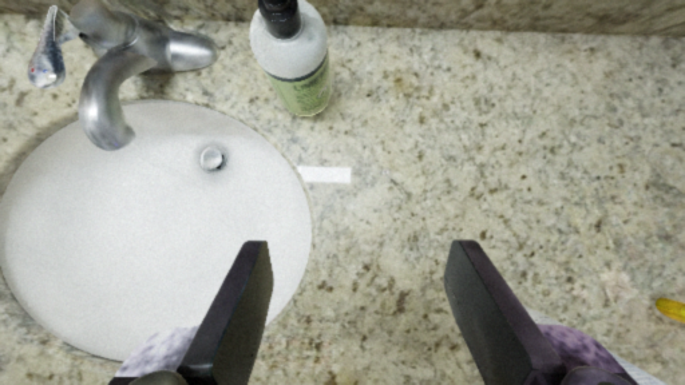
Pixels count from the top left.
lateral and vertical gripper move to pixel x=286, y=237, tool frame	0.102 m left and 0.213 m down
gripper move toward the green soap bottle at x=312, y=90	0.036 m left, 0.032 m up and 0.204 m forward
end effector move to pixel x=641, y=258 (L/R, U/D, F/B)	0.380 m right, 0.167 m down and 0.173 m forward
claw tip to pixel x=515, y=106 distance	0.355 m
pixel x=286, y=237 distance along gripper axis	0.274 m
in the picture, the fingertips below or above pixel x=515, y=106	below
